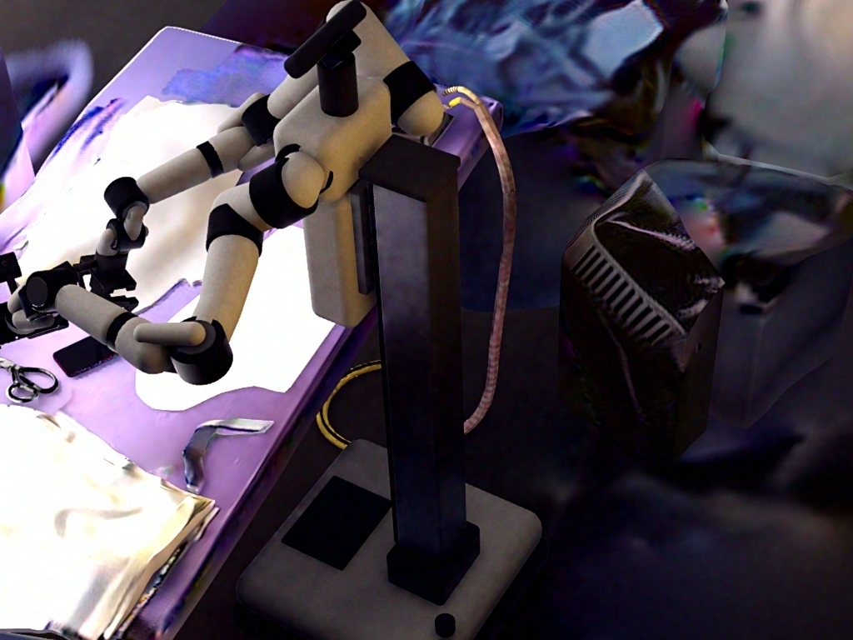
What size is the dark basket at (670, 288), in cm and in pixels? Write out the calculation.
True size ≈ 60.0 cm
Edges: (621, 443), (654, 181)
Size in pixels = √((654 - 621)² + (443 - 181)²) = 264 px
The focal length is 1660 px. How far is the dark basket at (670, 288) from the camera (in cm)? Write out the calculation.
Distance from the camera = focal length · true size / size in pixels = 1660 · 60.0 / 264 = 377.3 cm
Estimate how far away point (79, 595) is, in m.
2.609
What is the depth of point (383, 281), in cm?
273.6
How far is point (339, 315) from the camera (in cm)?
280.1
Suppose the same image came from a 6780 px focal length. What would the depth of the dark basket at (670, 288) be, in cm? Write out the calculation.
Distance from the camera = focal length · true size / size in pixels = 6780 · 60.0 / 264 = 1540.9 cm
